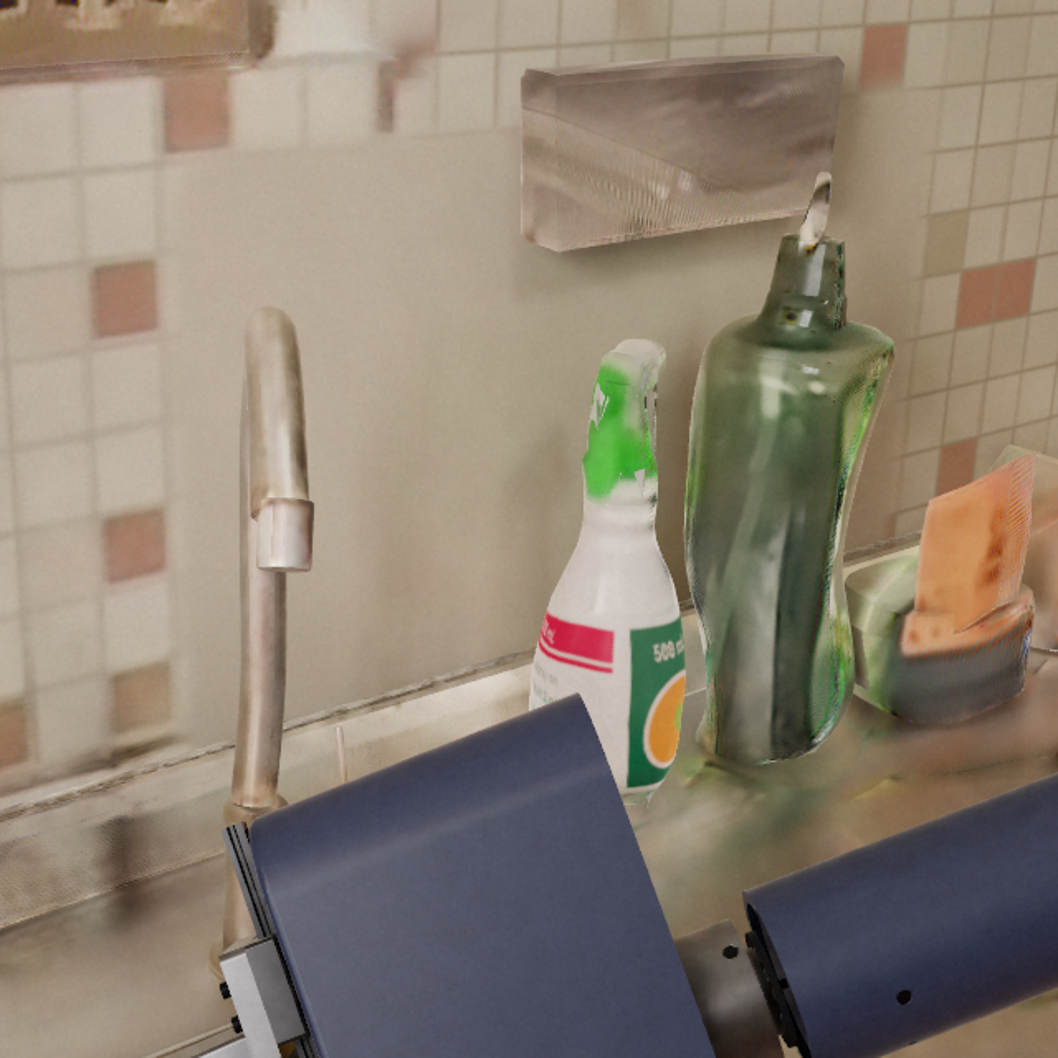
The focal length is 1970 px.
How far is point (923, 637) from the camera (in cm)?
101.9
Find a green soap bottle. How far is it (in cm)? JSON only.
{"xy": [751, 505], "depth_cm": 93.6}
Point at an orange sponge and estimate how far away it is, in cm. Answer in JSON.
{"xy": [939, 622], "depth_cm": 101.9}
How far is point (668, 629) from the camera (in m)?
0.910
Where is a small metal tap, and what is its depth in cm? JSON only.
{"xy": [276, 541], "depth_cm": 58.2}
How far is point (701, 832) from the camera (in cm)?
92.2
